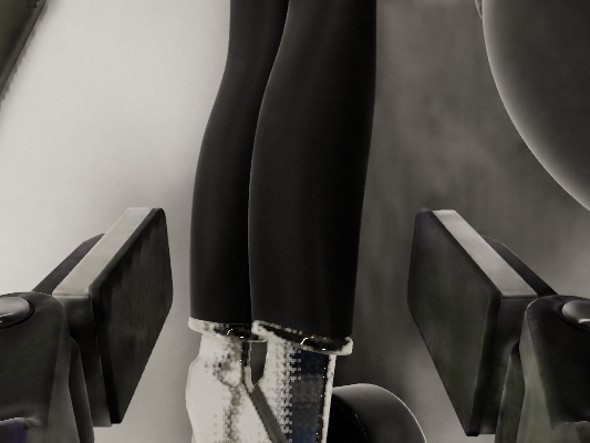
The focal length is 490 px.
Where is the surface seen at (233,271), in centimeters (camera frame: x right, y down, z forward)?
(-1.3, 1.0, 10.1)

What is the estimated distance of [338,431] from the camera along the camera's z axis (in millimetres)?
104

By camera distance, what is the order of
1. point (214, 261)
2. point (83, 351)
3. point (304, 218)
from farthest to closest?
point (214, 261) → point (304, 218) → point (83, 351)

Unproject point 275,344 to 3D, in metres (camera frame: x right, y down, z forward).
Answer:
(-0.004, 0.024, 0.096)

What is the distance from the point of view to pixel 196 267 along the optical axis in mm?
110

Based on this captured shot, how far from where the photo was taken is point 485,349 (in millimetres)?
63

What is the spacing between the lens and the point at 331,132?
0.09 m

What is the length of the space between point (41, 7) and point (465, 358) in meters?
0.15

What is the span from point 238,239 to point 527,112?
58 mm

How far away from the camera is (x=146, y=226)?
0.270 feet

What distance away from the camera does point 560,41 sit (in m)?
0.06

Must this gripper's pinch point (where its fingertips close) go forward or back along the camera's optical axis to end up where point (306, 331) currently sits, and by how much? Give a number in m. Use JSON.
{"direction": "back", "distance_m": 0.017}

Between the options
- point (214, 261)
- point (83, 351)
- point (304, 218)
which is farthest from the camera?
point (214, 261)

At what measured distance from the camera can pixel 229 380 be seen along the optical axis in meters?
0.10

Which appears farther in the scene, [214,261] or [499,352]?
[214,261]

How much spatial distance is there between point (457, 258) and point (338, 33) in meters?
0.05

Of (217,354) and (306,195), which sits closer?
(306,195)

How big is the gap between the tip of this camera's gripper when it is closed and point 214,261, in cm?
1.6

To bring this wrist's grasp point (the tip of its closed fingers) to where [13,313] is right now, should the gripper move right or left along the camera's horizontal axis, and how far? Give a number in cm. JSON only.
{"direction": "left", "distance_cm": 2.8}

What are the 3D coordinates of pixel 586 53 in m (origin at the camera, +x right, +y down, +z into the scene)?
(0.036, -0.021, 0.061)

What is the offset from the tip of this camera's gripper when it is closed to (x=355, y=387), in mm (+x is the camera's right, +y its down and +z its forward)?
(14, 28, 2)

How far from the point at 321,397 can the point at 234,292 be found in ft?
0.09

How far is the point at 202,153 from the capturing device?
4.54 inches

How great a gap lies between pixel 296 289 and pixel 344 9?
0.05m

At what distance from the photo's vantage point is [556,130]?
73mm

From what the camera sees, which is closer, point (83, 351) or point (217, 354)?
point (83, 351)
